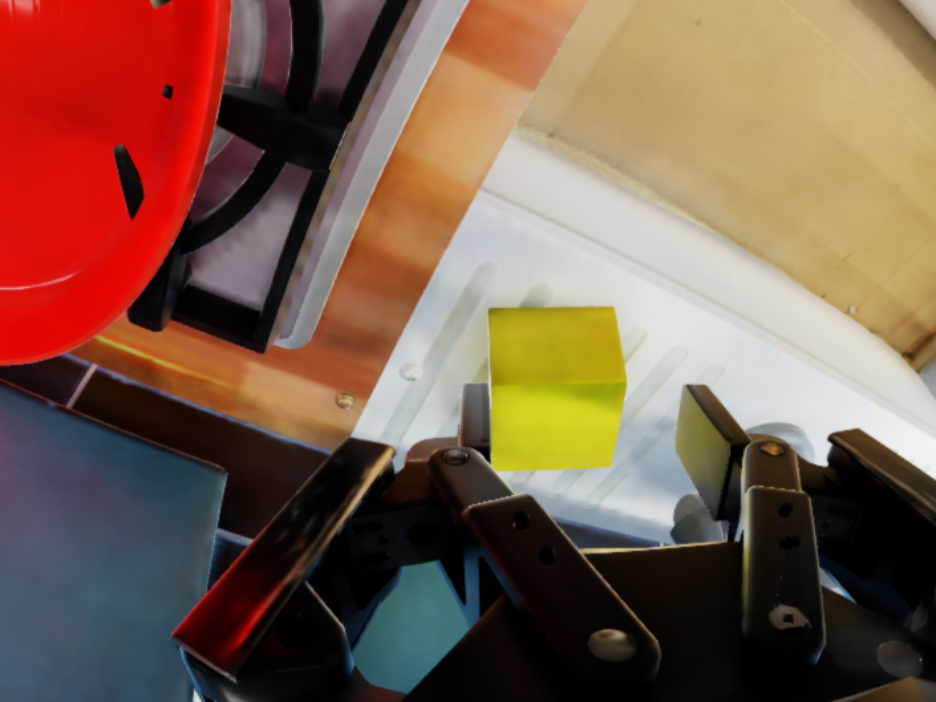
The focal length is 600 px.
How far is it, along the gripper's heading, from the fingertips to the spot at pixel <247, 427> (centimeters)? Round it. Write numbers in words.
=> Four centimetres
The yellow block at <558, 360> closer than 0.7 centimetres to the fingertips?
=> No
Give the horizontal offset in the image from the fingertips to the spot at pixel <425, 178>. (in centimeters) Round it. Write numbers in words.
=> Left: four centimetres
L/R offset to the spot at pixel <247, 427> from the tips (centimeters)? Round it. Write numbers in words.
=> Left: twelve centimetres
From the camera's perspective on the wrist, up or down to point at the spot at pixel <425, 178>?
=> Up
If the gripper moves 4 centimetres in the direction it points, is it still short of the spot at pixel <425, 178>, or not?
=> No
